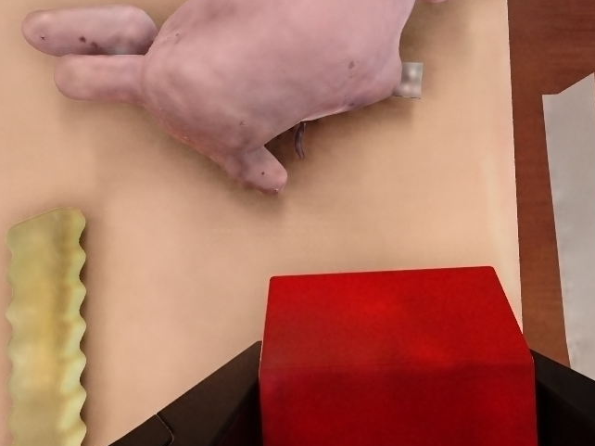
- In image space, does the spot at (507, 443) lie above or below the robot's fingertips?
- The spot at (507, 443) appears below the robot's fingertips in the camera image.
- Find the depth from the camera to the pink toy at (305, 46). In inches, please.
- Its depth is about 4.0 in.
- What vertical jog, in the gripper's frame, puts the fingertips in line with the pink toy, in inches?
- Around 2.3 in up, I think.
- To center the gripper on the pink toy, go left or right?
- Hmm, left.
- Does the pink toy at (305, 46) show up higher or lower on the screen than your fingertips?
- In the image, the pink toy at (305, 46) appears higher than the fingertips.
